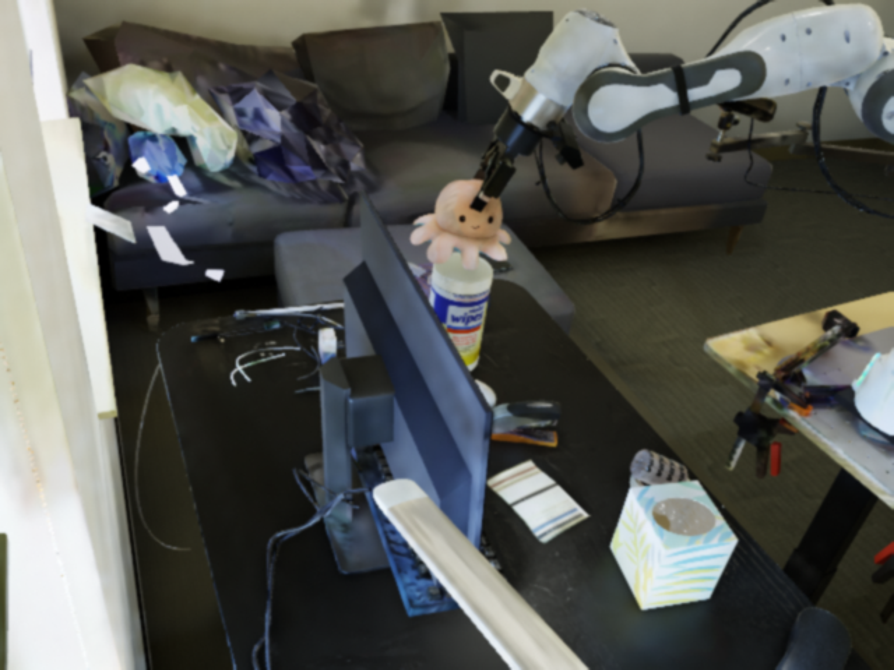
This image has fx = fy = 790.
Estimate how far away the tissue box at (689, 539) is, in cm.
118.5
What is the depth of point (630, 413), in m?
1.47
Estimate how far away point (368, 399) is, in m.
1.03
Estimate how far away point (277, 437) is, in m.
1.32
